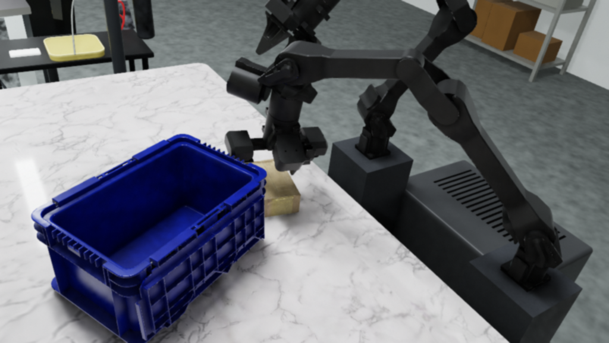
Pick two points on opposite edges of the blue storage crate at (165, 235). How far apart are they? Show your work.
Actual size ≈ 34.9 cm
Endpoints: (57, 292), (266, 182)
Size in pixels = sqrt((266 - 57)^2 + (292 - 182)^2) = 236 px
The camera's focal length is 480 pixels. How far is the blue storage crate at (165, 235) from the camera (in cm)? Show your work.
Depth = focal length * actual size / size in pixels = 480 * 34.9 / 236 = 71.0 cm
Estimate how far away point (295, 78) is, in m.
0.77
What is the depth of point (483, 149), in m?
0.75
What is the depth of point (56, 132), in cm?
109.2
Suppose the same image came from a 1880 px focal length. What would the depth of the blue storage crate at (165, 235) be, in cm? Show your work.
Depth = focal length * actual size / size in pixels = 1880 * 34.9 / 236 = 278.0 cm
